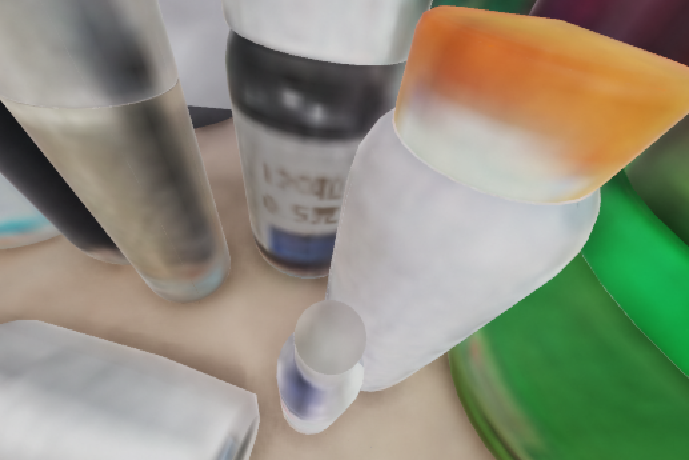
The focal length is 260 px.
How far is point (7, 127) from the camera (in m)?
0.067
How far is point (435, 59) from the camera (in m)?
0.029
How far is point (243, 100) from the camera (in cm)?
7.0
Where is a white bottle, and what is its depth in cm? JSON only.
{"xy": [417, 232], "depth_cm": 3.5}
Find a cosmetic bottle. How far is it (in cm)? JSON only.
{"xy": [153, 150], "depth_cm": 6.1}
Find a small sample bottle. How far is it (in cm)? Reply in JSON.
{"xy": [315, 364], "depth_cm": 4.4}
